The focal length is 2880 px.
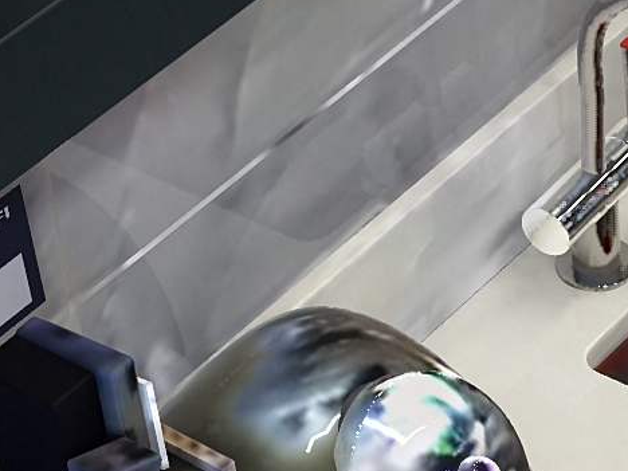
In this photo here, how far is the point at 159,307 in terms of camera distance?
157.2 cm

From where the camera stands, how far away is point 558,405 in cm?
171.5

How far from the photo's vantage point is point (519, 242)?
5.991 feet

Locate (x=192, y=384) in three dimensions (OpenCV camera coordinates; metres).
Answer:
(-0.063, 0.078, 1.508)

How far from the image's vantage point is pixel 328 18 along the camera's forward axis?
1.60m

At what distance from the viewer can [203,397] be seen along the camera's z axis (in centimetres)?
148.4

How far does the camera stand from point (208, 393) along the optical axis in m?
1.48

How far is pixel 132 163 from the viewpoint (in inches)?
59.47

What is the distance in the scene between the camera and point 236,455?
4.758 feet

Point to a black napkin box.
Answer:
(51, 456)

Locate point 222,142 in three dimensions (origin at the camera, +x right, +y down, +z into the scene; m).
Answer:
(-0.050, -0.050, 1.566)
